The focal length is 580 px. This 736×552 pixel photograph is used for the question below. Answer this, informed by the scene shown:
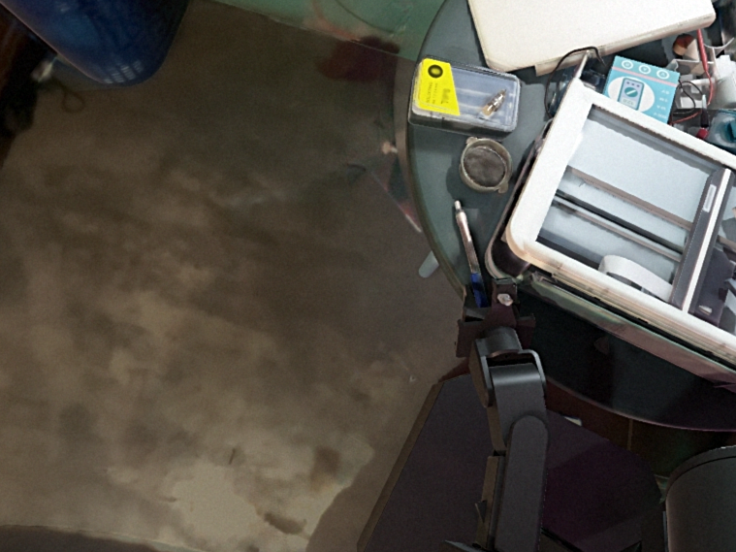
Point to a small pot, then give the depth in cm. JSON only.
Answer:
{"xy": [498, 147], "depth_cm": 88.1}

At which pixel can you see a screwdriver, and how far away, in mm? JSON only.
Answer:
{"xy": [477, 275], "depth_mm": 843}

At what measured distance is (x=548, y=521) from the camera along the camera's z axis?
141.5 cm

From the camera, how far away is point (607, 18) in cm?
90.2

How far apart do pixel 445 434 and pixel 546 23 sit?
964 mm

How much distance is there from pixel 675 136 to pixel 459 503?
100.4cm

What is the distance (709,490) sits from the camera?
0.38 m

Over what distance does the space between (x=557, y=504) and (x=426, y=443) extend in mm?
352

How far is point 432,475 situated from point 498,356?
817 mm

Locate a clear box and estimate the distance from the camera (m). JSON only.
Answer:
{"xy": [448, 97], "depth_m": 0.861}

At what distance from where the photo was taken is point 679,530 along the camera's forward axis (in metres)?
0.39

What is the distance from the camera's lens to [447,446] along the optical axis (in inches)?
56.89

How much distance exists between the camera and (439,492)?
142.1 cm

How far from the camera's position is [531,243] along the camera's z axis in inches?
27.97

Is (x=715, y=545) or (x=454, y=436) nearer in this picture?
(x=715, y=545)

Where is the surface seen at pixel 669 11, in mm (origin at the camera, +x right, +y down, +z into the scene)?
(465, -407, 888)

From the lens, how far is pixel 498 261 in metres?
0.86

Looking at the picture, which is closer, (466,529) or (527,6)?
(527,6)

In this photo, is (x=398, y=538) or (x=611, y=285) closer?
(x=611, y=285)

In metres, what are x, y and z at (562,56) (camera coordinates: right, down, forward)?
(0.307, -0.345, 0.908)
